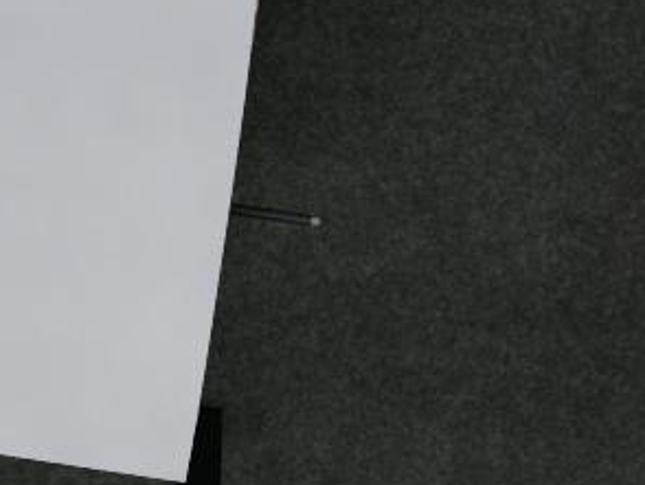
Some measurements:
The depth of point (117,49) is 36.0 cm.
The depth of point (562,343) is 109.8 cm.
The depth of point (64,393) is 37.2 cm.
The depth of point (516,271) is 108.2 cm.
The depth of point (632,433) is 112.1 cm.
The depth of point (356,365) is 107.3 cm.
